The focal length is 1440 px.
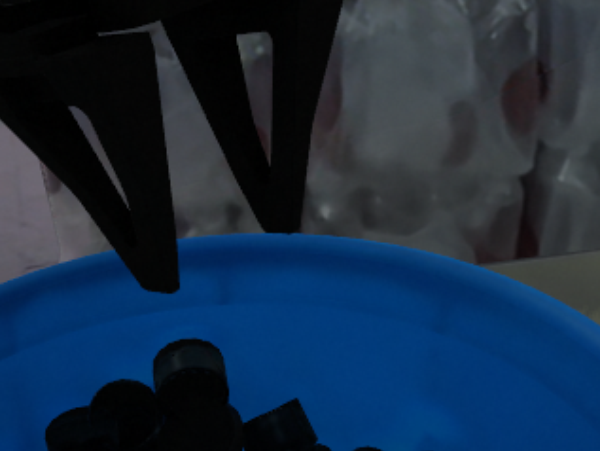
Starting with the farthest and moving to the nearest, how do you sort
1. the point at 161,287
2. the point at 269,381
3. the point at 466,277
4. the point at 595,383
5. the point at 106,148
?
the point at 269,381
the point at 466,277
the point at 595,383
the point at 161,287
the point at 106,148

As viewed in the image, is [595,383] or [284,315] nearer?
[595,383]

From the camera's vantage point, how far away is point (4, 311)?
0.590 metres

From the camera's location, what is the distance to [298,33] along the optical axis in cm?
38.6

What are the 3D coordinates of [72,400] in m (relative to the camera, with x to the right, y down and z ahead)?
(-0.097, 0.075, 0.612)

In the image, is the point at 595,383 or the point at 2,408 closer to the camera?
the point at 595,383

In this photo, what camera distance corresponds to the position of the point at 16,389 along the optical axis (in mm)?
597

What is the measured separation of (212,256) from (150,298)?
0.032 meters

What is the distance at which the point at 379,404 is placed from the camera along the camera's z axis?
61.4cm

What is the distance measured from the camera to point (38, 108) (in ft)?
1.281

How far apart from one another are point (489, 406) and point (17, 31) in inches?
11.01

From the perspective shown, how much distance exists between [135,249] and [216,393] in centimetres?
21.8

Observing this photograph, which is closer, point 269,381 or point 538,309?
point 538,309

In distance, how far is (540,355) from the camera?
56.0cm

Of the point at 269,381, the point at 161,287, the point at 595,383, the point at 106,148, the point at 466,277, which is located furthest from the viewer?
the point at 269,381

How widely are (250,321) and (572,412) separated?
5.67 inches

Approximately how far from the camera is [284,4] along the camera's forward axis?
0.386 m

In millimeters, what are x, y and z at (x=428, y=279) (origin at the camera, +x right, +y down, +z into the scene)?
(52, 22, 589)

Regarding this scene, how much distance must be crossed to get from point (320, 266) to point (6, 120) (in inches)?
9.38

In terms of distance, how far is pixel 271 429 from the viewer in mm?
597

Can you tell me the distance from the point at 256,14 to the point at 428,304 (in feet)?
0.735

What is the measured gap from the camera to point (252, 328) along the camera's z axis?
0.618m

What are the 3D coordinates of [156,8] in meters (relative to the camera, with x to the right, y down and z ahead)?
(-0.035, -0.053, 0.352)
